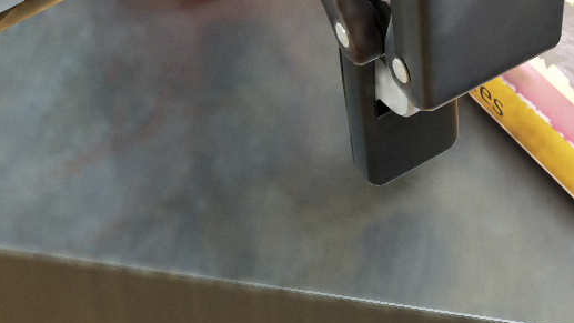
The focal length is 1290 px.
1. Can you tell how far the point at (526,210) is from the camera? Tell me briefly.
Seen from the camera, the point at (526,210) lies at a depth of 26.1 cm.
2. what depth is the point at (113,150) at
Tell me briefly.
Measured from the camera, the point at (113,150) is 27.4 cm away.
3. Say the depth of the point at (142,243). Tell me briefly.
The point at (142,243) lies at roughly 25.6 cm from the camera.
4. how far away is the point at (145,69) from the camera in this shot
Tell me briefly.
Measured from the camera, the point at (145,69) is 29.2 cm away.
5. Report the depth value at the point at (323,118). Tell me briefly.
The point at (323,118) has a depth from the camera of 28.1 cm.
